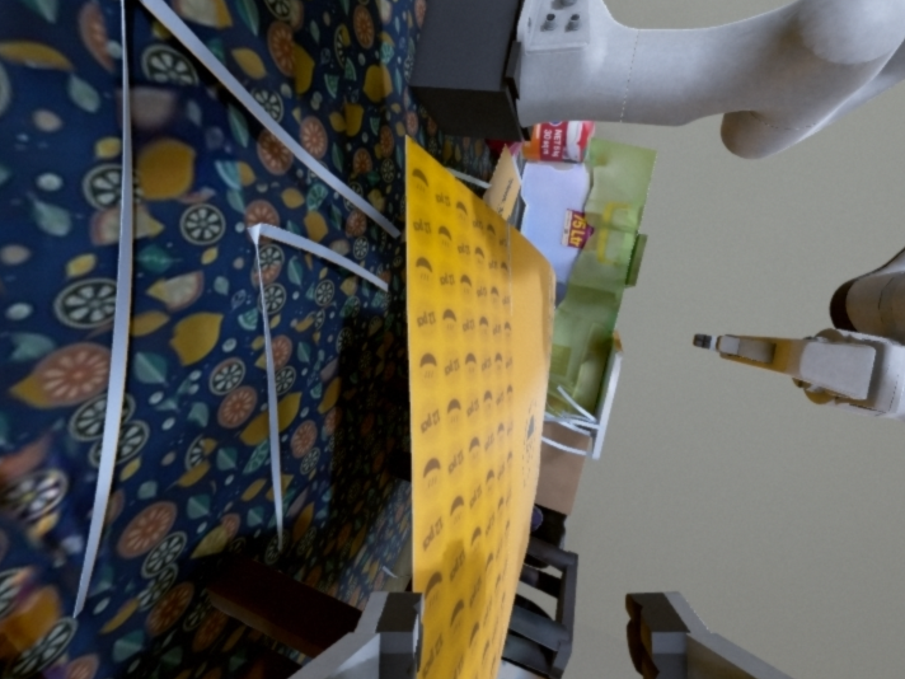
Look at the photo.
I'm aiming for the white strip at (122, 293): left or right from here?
left
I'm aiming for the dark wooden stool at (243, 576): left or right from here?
left
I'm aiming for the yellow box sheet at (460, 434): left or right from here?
left
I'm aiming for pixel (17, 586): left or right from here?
left
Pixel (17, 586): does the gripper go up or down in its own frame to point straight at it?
down
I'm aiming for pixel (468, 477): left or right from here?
left
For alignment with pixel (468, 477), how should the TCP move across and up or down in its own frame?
0.021 m left, then 0.017 m down
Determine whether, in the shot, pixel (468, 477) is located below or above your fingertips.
above
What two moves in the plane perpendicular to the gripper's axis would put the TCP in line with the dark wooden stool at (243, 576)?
0.239 m left, then 0.152 m down
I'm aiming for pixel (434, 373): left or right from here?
left
